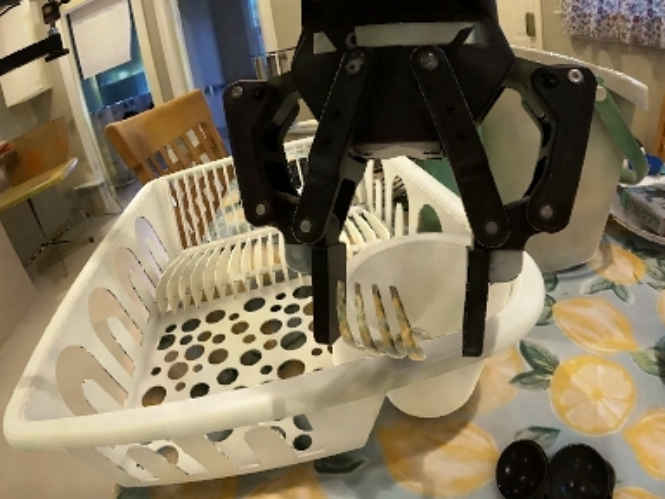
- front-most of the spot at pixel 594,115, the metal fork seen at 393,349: the metal fork seen at 393,349
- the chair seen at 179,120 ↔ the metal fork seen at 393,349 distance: 83.5 centimetres
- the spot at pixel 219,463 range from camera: 20.6 centimetres
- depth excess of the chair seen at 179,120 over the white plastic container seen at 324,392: 63.8 centimetres
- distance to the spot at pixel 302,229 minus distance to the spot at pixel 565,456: -4.9 centimetres
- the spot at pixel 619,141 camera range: 24.4 centimetres
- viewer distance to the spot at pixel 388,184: 41.9 centimetres
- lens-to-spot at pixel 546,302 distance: 32.2 centimetres
